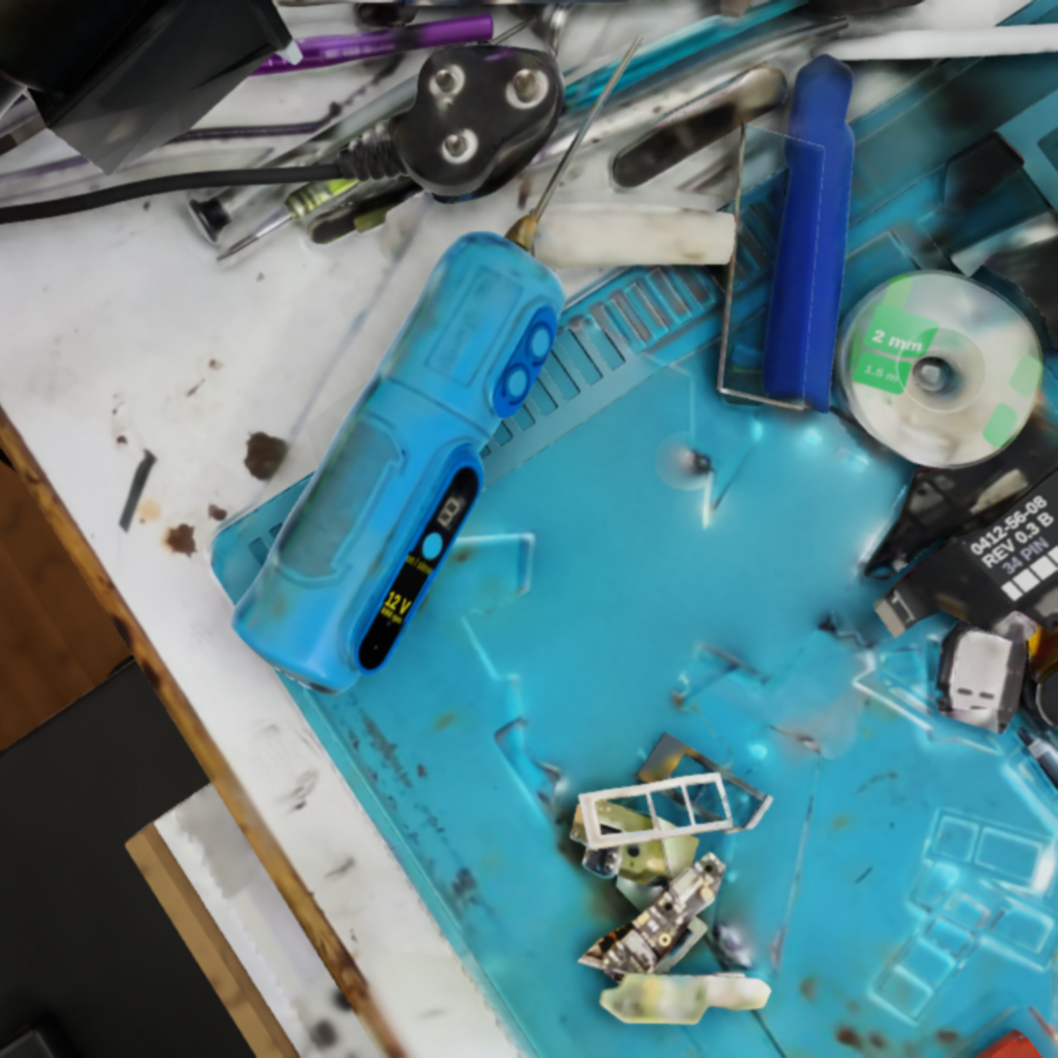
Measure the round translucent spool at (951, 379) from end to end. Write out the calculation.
Actual span ≈ 5.2 cm
Opposite edges: (867, 294), (1012, 440)
Span in the image = sqrt((1012 - 867)^2 + (440 - 294)^2) = 206 px
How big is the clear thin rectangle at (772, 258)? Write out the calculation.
Actual span ≈ 7.1 cm
Opposite edges: (759, 400), (784, 135)
Span in the image = sqrt((784 - 759)^2 + (400 - 135)^2) = 266 px
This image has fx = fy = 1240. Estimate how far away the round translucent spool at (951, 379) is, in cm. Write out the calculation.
Distance = focal length * actual span / span in the image = 1240 * 5.2 / 206 = 31.3 cm
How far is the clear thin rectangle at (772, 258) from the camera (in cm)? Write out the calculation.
Distance = focal length * actual span / span in the image = 1240 * 7.1 / 266 = 33.1 cm
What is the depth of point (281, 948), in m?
0.393
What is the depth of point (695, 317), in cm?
33.8
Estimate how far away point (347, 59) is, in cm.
34.8
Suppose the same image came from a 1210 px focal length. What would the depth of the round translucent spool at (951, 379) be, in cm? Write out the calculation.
Distance = focal length * actual span / span in the image = 1210 * 5.2 / 206 = 30.5 cm
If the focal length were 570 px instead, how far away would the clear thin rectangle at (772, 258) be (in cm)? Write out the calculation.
Distance = focal length * actual span / span in the image = 570 * 7.1 / 266 = 15.2 cm
